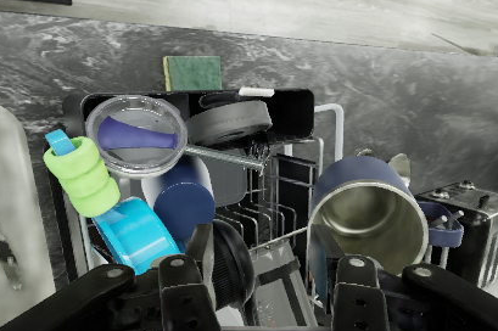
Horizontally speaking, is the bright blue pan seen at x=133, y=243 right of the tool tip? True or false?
False.

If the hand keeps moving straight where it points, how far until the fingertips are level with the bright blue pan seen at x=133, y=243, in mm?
109 millimetres.

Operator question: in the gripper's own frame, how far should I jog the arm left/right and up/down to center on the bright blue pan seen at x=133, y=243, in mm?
Left by 97 millimetres / down by 48 millimetres.

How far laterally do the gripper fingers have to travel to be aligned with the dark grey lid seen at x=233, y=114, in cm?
Left by 1.8 centimetres.

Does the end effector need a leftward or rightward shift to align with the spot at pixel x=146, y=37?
Left.

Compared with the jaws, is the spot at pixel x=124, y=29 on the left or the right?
Left.

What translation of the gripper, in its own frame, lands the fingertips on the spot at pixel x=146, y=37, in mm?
Left by 134 millimetres / up by 141 millimetres / forward by 329 millimetres.

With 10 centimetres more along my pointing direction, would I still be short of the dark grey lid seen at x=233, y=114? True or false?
True.

